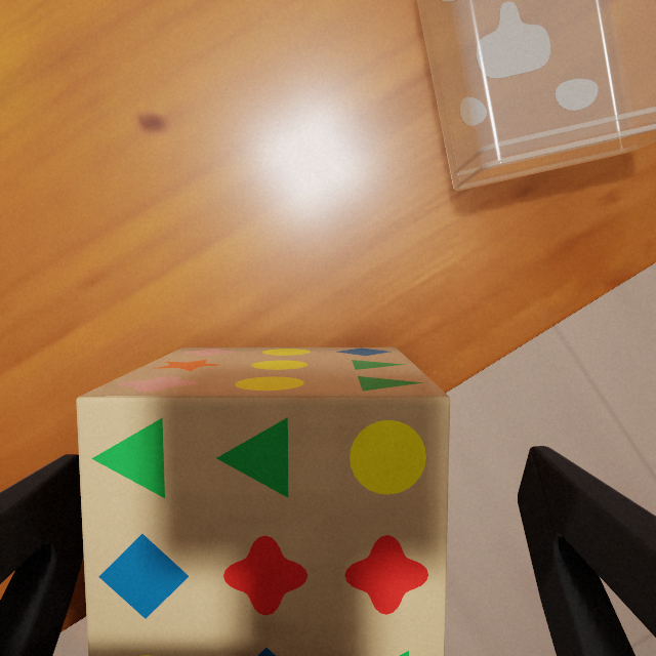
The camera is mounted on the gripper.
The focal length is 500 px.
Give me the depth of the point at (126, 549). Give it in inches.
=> It's 3.0 in away.
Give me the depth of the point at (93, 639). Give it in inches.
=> It's 3.0 in away.
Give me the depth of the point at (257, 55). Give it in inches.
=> It's 4.8 in away.
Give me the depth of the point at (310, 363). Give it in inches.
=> It's 4.0 in away.
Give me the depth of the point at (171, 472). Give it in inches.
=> It's 2.9 in away.
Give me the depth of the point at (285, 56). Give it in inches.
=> It's 4.8 in away.
